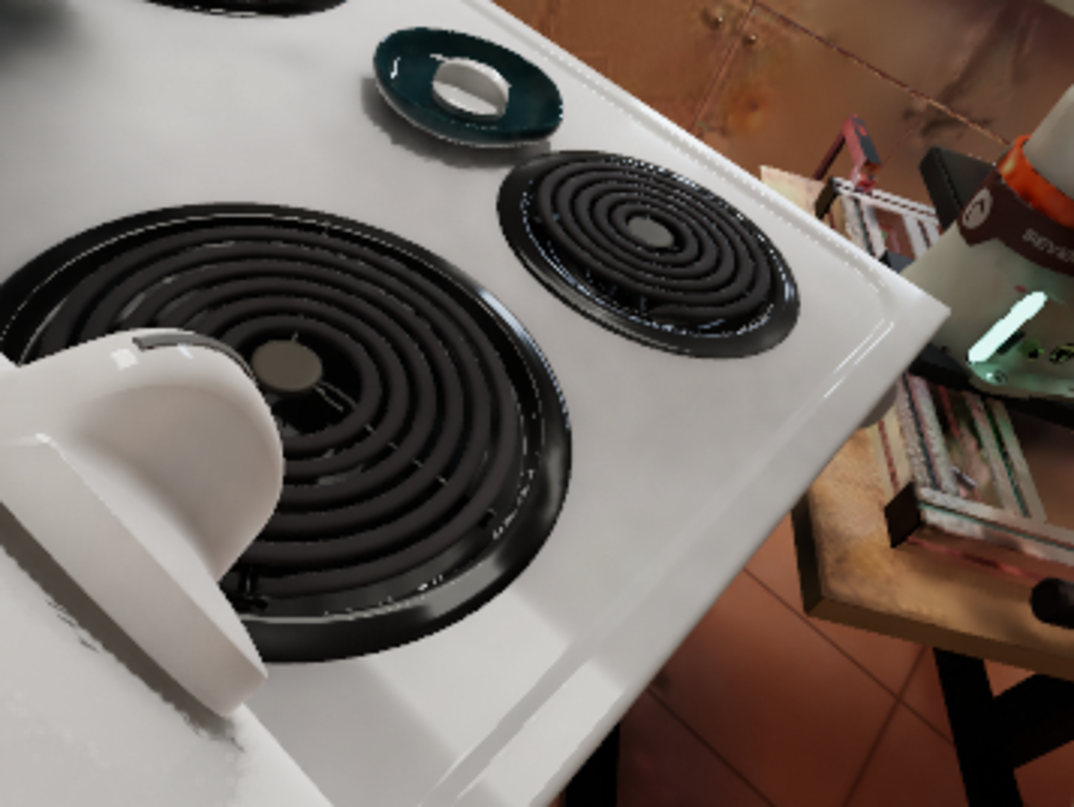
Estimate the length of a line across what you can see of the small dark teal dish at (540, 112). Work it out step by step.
Physical size ≈ 12.4 cm
Opposite edges: (373, 62), (562, 116)
Size in the image = √((562 - 373)² + (116 - 62)²) = 197 px
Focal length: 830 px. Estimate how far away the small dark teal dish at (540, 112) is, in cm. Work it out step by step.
Depth = focal length · physical size / size in the image = 830 · 12.4 / 197 = 52.2 cm
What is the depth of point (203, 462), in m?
0.084
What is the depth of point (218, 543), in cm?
9.6
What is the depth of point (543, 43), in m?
0.645
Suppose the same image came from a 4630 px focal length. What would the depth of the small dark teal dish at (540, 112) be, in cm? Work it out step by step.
Depth = focal length · physical size / size in the image = 4630 · 12.4 / 197 = 291.4 cm
